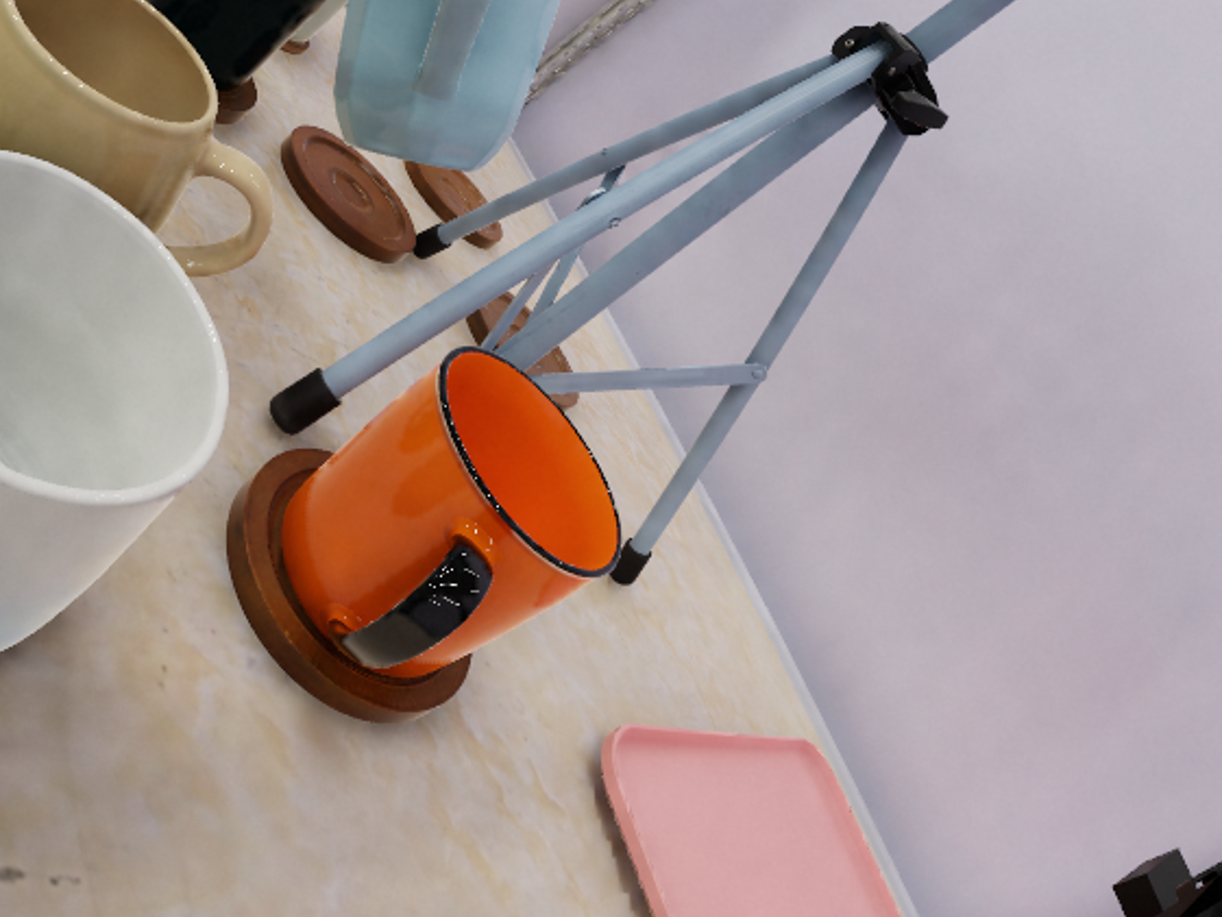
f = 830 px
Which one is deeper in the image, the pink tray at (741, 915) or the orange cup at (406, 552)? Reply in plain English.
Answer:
The pink tray is farther.
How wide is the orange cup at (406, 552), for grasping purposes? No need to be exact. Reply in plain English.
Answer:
8 cm or so.
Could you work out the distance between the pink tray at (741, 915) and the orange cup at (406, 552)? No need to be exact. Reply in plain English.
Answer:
Around 28 cm, point to point.
